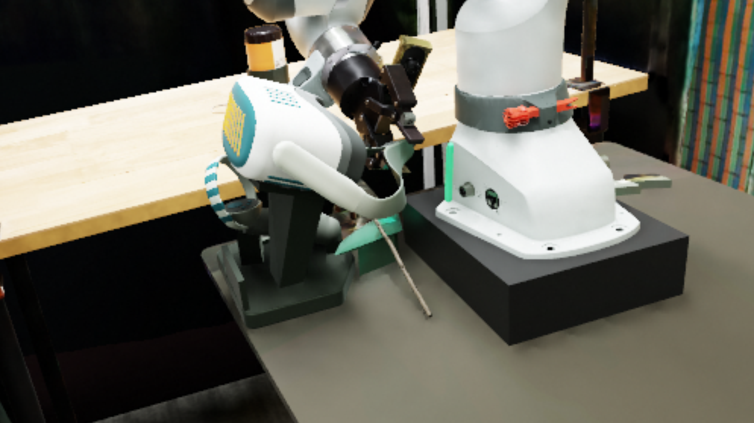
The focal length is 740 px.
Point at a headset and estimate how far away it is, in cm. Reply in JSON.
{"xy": [264, 120], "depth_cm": 71.6}
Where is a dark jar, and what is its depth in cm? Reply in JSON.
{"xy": [264, 49], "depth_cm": 137.6}
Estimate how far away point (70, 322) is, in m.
2.06
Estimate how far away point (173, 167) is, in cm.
117.0
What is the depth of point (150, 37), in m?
1.77
